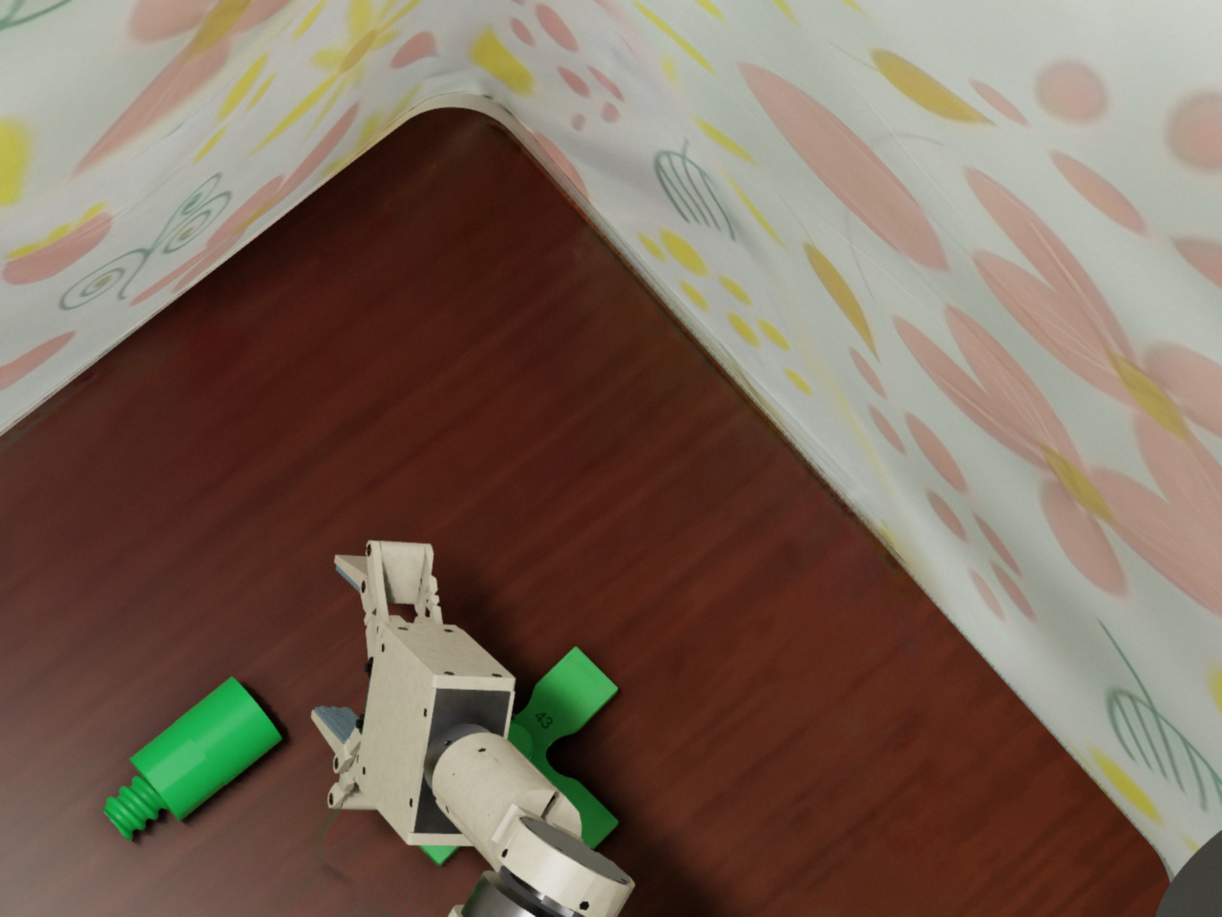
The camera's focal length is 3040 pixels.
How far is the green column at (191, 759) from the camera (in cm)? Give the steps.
Real span ~ 9.5 cm
Opposite edges: (113, 823), (259, 705)
Span in pixels = sqrt((259 - 113)**2 + (823 - 705)**2) = 188 px
Depth = focal length * real span / span in pixels = 3040 * 9.5 / 188 = 153.6 cm
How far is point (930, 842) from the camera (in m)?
1.602
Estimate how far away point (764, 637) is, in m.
1.625
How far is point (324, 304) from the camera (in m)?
1.658
